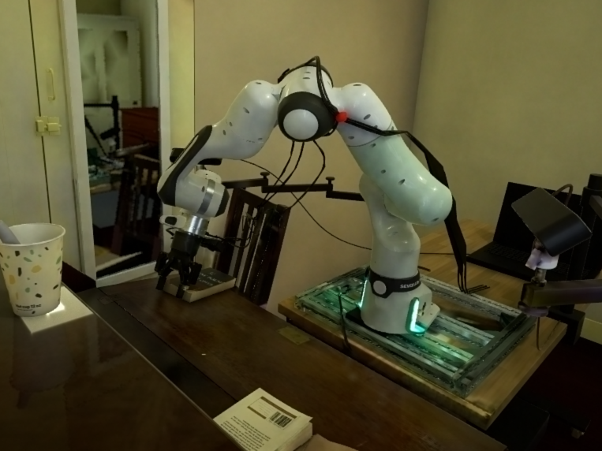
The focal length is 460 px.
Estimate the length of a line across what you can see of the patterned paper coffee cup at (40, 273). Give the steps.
Real span ≈ 13.1 cm
Endpoints: (24, 223), (52, 311)
Span in pixels = √((52 − 24)² + (311 − 223)²) = 92 px
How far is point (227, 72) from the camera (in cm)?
194.8
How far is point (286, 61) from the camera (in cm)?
217.5
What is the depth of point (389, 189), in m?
1.00
